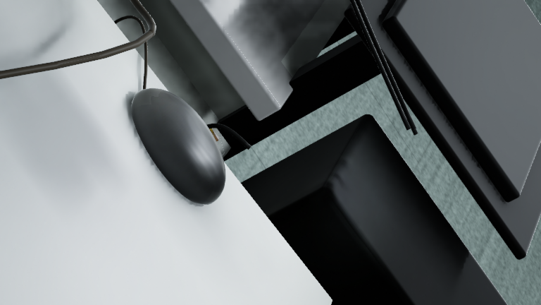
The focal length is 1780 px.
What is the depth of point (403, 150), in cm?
352.9
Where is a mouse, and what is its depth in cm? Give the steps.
Location: (177, 134)
Endpoints: (143, 89), (217, 199)
Apparent size = √((217 − 143)² + (199 − 89)²) = 133 px
Actual size ≈ 10.9 cm
Depth = focal length × actual size / apparent size = 1780 × 10.9 / 133 = 145.9 cm
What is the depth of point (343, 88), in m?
1.846
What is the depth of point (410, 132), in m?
3.584
